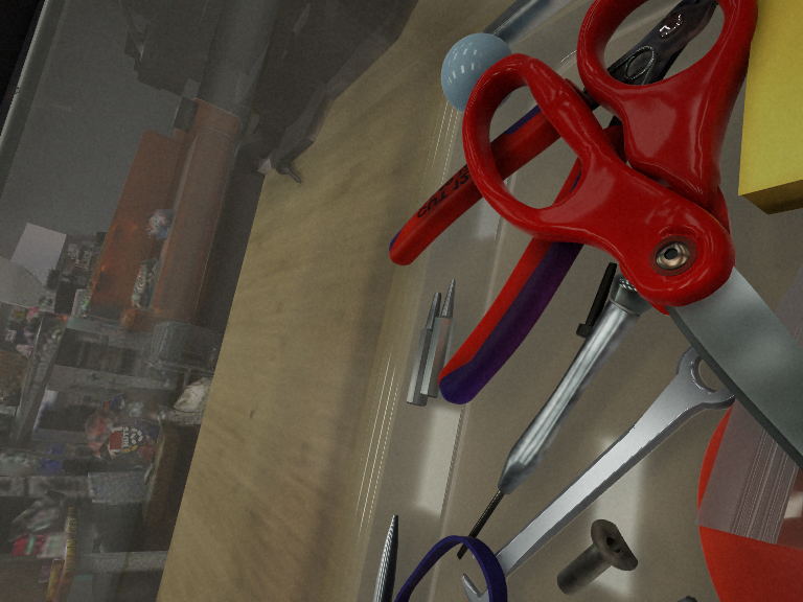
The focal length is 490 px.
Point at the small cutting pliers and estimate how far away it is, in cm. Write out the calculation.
Position in the image: (519, 288)
Edges: (491, 306), (529, 332)
Span in pixels = sqrt((529 - 491)^2 + (332 - 306)^2) = 46 px
True span: about 1.3 cm
Depth = focal length * true span / span in pixels = 490 * 1.3 / 46 = 13.8 cm
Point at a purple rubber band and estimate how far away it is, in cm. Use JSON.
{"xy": [485, 563], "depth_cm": 12.2}
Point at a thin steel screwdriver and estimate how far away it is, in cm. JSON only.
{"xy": [615, 317], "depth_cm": 11.0}
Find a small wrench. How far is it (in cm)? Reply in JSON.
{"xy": [688, 393], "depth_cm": 9.8}
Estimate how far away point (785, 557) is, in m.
0.074
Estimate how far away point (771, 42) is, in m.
0.095
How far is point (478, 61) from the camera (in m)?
0.160
